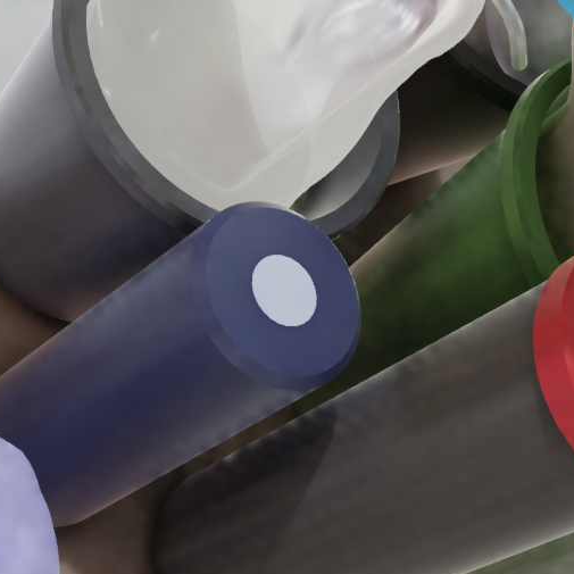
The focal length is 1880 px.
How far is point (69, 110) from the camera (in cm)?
74.3
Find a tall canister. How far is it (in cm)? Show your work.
Location: (454, 499)
Opposite edges: (390, 366), (465, 573)
Span in pixels = √((465 − 390)² + (573 − 366)²) = 220 px
Physical span ≈ 8.6 cm
Depth = focal length × physical span / span in pixels = 1880 × 8.6 / 220 = 73.5 cm
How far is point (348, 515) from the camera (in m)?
0.735
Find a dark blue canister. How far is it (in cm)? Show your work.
Location: (143, 385)
Opposite edges: (118, 288), (229, 437)
Span in pixels = √((229 − 118)² + (437 − 288)²) = 186 px
Physical span ≈ 7.2 cm
Depth = focal length × physical span / span in pixels = 1880 × 7.2 / 186 = 72.8 cm
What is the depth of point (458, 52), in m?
0.828
